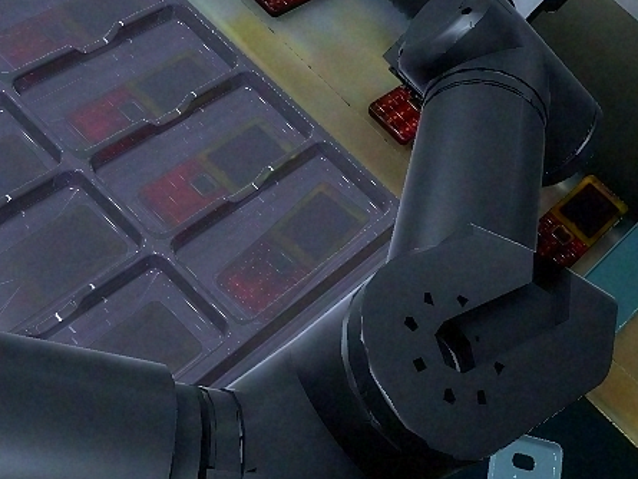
If I'm looking through this camera, how far away is point <552, 78>? Measure in m.
~0.482 m.

Estimate the camera's range to point <463, 168>. Measure in m.
~0.407 m.

At what distance from the camera does point <29, 387> appear? Measure in m.
~0.252 m.

Is point <505, 296> less than 0.2 m out from the lens? Yes or no?
No.

Depth reading at point <459, 240>? Measure in m.
~0.322 m.

Please determine how far apart point <459, 240> and point <505, 296> are. Measure in m.
~0.029 m.

